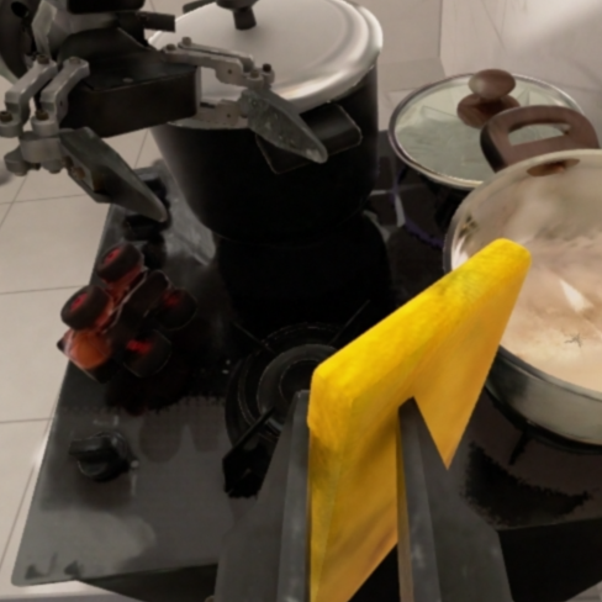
how far ahead along the gripper direction is the pan support at (368, 312)
A. 247 millimeters
B. 431 millimeters
Answer: A
Need the left-right offset of the pan support at (368, 312) wrt the fingertips.
A. 27 millimeters to the right
B. 27 millimeters to the left
Answer: A
